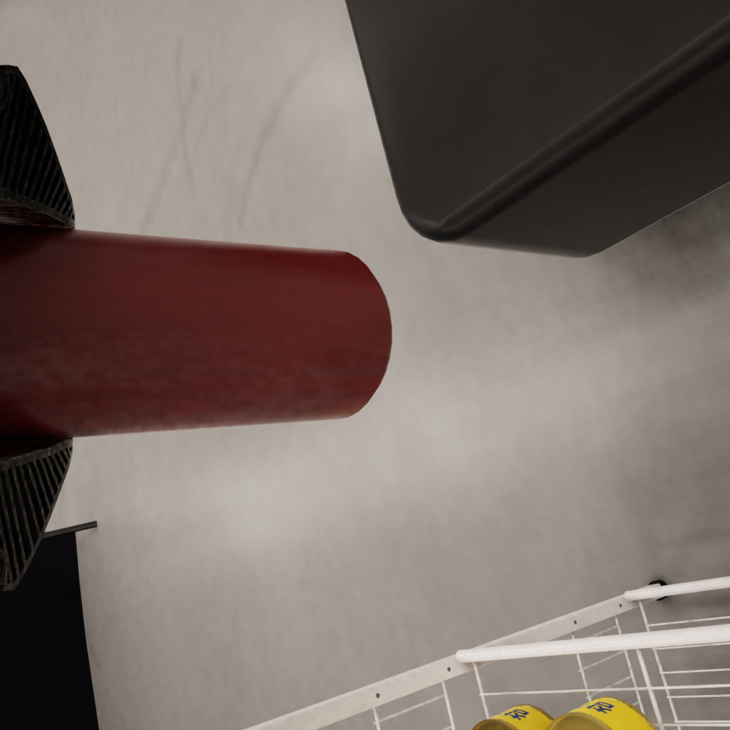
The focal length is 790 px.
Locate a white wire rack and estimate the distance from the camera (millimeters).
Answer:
(482, 656), 644 millimeters

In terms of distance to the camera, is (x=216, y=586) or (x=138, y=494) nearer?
(x=216, y=586)

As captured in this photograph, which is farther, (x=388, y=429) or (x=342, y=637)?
(x=342, y=637)

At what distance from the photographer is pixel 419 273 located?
1.186 metres

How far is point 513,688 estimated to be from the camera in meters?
1.050

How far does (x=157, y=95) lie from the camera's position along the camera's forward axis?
1888 millimetres

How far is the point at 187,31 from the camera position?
1765mm

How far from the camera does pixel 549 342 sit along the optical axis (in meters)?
1.001

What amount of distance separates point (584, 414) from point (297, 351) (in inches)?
32.15

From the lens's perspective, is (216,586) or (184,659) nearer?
(216,586)

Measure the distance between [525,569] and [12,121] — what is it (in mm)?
976

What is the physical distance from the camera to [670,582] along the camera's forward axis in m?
0.875

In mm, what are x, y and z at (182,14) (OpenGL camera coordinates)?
(-410, 788, -1785)

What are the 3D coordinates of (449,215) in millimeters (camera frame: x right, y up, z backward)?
(76, 134, -707)

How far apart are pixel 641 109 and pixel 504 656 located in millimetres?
428

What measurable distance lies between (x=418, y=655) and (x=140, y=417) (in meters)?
1.105

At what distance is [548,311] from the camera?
3.287 feet

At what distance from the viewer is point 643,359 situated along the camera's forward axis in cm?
89.9
